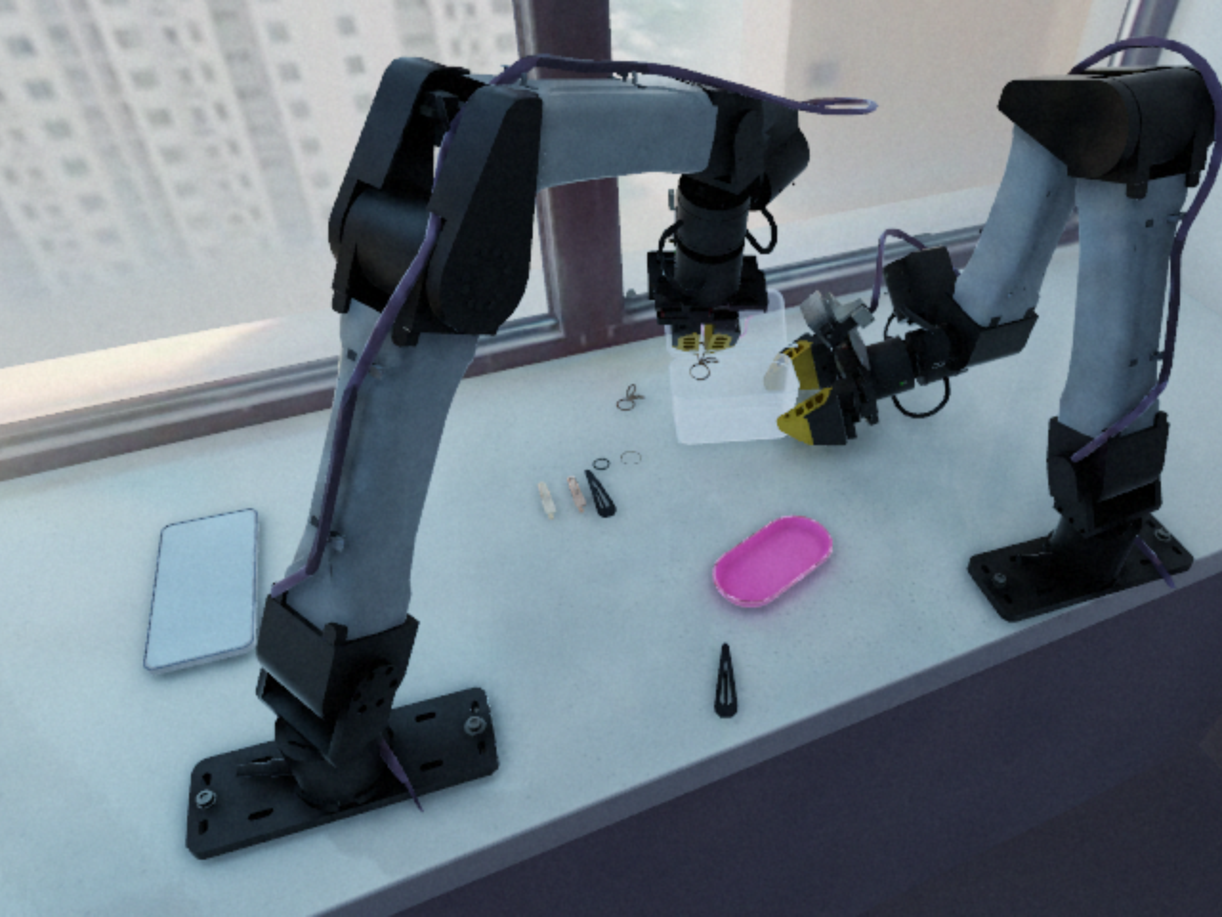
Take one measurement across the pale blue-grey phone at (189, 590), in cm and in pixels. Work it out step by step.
Physical span ≈ 8.4 cm
Opposite edges: (152, 590), (257, 592)
Apparent span = √((257 − 152)² + (592 − 590)²) = 105 px
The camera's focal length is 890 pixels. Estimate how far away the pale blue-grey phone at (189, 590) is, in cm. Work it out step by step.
Distance = focal length × physical span / apparent span = 890 × 8.4 / 105 = 71.2 cm
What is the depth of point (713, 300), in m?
0.755
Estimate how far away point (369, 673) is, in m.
0.535
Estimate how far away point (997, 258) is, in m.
0.755
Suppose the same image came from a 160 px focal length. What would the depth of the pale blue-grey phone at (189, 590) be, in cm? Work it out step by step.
Distance = focal length × physical span / apparent span = 160 × 8.4 / 105 = 12.8 cm
